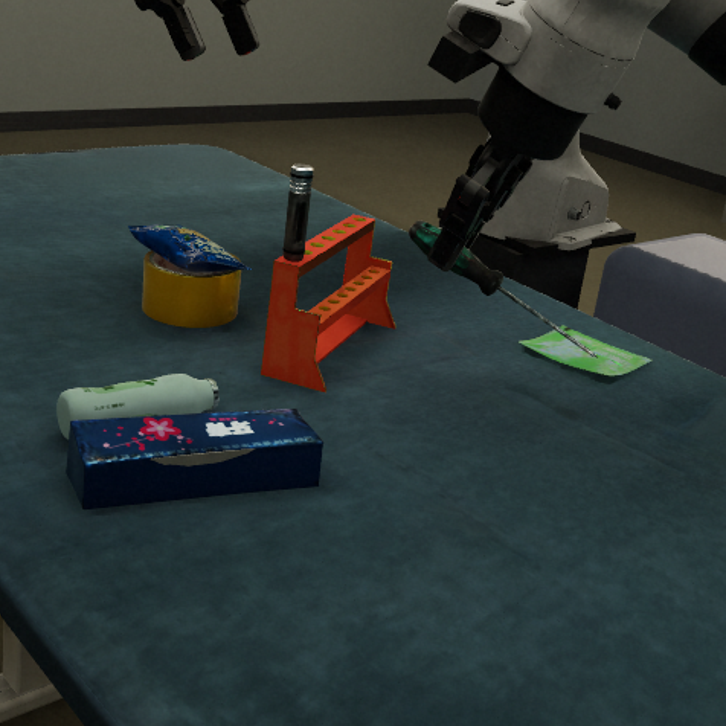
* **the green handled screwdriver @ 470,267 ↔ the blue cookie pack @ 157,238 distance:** 12 inches.
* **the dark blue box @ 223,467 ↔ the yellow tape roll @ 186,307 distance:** 11 inches.
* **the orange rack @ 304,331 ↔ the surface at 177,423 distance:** 7 inches.
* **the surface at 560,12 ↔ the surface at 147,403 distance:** 16 inches.
